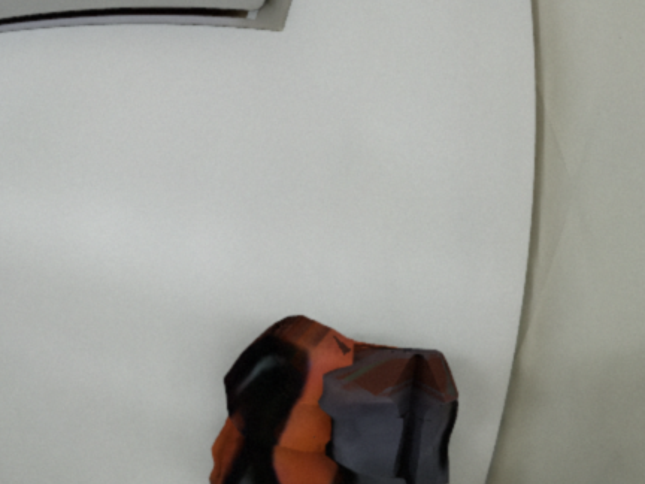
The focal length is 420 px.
### Work out whether the spot at (468,427) or the spot at (606,287) is the more distant one. Use a full sentence.
For the spot at (468,427) versus the spot at (606,287), the deeper object is the spot at (468,427).

### What's the camera's distance to the spot at (508,320)? Use a full sentence.
The distance between the lens and the spot at (508,320) is 10.1 in.

### So how far away from us is the spot at (132,242) in this picture? Use a full sentence.
From the viewpoint of this photo, the spot at (132,242) is 10.4 in away.

